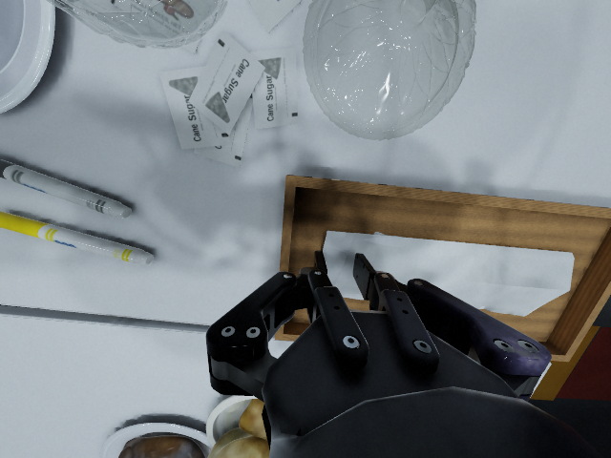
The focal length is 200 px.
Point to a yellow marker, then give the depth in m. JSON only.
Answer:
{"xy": [90, 245], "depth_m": 0.179}

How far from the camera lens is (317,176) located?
0.580 ft

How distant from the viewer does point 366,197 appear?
0.572 ft

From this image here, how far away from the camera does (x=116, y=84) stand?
0.156m

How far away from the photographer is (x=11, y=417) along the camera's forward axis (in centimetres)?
26.3

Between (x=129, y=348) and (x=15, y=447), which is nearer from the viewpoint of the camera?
(x=129, y=348)

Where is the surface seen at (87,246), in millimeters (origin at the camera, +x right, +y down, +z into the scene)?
(-198, 16, 179)

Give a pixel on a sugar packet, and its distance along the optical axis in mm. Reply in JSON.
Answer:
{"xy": [269, 98], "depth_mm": 157}

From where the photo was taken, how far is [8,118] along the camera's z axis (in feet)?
0.533

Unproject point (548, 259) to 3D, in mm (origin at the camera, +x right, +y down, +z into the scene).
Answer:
(227, 28, 185)

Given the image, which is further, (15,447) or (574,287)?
(15,447)

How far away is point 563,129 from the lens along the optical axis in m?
0.167

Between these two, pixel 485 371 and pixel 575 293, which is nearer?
pixel 485 371

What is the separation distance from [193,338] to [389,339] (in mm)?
235

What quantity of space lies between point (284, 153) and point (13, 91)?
0.203 m

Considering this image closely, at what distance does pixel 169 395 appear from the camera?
0.831 ft

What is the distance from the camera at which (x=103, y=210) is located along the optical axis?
0.170 metres

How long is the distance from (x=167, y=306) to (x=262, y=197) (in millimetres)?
162

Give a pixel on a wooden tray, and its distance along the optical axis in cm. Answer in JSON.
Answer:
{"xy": [583, 307], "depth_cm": 19.5}

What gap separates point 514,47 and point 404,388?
245 mm
